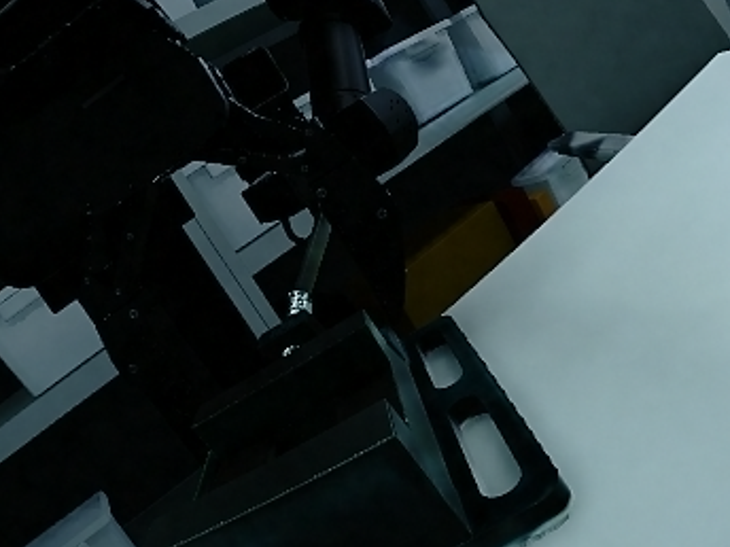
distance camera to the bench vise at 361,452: 136 mm
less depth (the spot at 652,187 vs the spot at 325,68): The spot at 652,187
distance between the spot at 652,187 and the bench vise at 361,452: 245 mm
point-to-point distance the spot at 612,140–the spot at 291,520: 618 mm
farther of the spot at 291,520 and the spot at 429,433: The spot at 429,433
